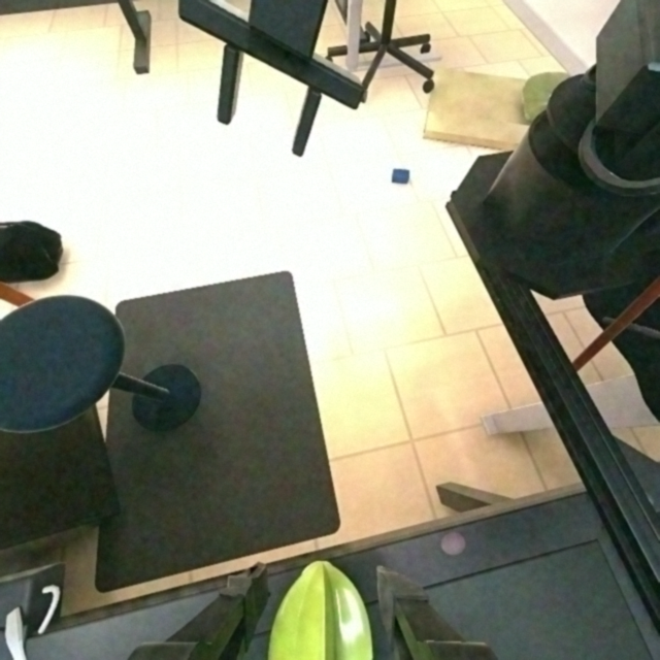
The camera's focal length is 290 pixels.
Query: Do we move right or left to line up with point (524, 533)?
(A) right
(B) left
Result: A
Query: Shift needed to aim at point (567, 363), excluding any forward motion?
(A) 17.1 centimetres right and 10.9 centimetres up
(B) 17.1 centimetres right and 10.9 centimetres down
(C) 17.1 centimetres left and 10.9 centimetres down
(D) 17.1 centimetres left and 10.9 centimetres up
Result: A
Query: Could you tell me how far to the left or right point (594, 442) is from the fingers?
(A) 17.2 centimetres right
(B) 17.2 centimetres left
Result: A
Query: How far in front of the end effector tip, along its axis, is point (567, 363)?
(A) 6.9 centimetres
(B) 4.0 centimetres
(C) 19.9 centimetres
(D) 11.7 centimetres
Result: B
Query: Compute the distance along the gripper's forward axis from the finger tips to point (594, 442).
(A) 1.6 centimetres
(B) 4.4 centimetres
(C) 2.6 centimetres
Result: C
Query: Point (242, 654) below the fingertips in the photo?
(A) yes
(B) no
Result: A
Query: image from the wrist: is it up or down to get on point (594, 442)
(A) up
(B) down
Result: A
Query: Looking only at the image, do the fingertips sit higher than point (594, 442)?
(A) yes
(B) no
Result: B
